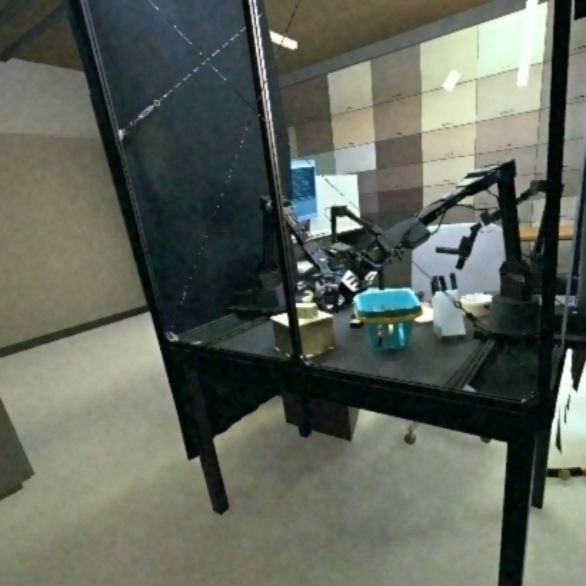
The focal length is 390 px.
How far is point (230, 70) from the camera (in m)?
1.514
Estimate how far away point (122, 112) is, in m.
1.186
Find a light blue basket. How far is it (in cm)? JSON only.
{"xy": [400, 302], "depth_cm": 126.3}
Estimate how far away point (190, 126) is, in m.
1.396
